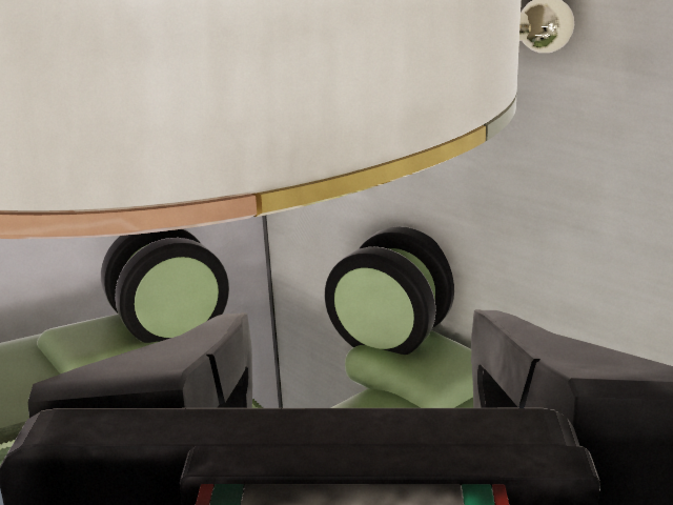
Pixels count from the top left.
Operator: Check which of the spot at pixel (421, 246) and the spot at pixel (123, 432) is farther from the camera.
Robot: The spot at pixel (421, 246).
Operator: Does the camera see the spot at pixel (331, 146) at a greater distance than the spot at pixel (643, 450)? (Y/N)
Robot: Y.
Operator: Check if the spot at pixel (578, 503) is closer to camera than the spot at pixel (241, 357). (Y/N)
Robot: Y.
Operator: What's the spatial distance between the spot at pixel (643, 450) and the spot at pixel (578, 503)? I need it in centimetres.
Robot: 2.0 centimetres.
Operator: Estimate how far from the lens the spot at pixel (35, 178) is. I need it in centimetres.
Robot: 21.6 centimetres.
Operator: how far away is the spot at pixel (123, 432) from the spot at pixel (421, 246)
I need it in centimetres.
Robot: 34.6 centimetres.
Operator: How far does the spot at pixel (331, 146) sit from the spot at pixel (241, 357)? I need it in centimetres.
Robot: 8.3 centimetres.
